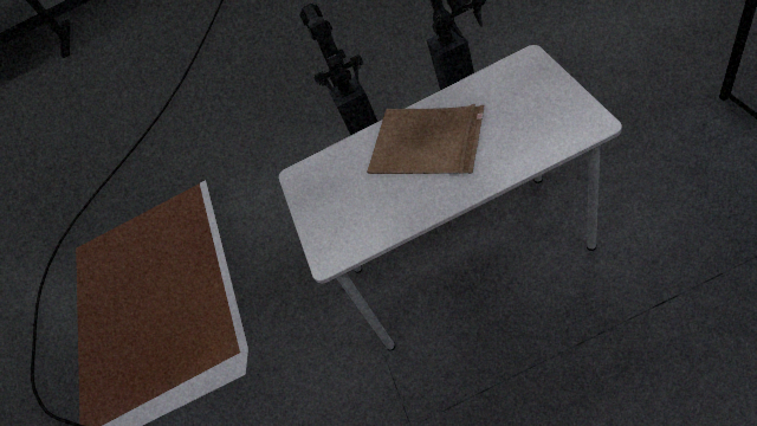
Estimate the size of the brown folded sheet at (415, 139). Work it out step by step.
True span ≈ 40.6 cm
Endpoints: (377, 139), (479, 139)
Apparent span = 479 − 377 = 102 px
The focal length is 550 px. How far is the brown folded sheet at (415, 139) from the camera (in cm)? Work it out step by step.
Distance from the camera = focal length × true span ÷ apparent span = 550 × 40.6 ÷ 102 = 218.9 cm
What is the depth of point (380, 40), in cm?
389.3
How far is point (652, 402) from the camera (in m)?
2.109
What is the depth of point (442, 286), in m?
2.648
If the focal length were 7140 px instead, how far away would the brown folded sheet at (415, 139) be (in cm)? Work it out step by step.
Distance from the camera = focal length × true span ÷ apparent span = 7140 × 40.6 ÷ 102 = 2842.0 cm
